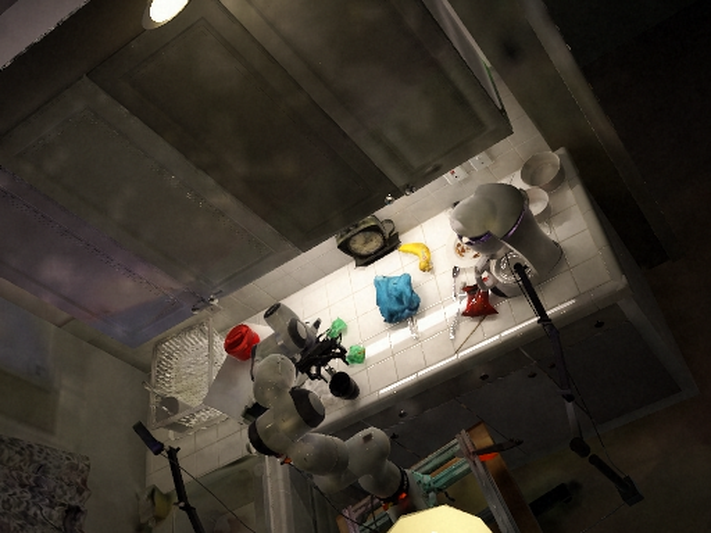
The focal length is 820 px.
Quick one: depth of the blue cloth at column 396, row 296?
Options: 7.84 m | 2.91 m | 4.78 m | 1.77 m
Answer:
2.91 m
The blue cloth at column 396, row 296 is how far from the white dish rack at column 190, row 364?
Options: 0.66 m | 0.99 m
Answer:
0.99 m
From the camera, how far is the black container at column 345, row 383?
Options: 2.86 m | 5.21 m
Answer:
2.86 m
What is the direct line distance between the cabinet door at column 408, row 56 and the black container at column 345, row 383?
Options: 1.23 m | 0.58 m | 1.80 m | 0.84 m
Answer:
1.23 m
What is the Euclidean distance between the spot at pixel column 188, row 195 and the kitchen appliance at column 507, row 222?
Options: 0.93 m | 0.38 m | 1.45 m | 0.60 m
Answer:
0.93 m
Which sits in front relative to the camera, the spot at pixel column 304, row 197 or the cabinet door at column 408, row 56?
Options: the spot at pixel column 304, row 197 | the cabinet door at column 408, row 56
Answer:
the cabinet door at column 408, row 56
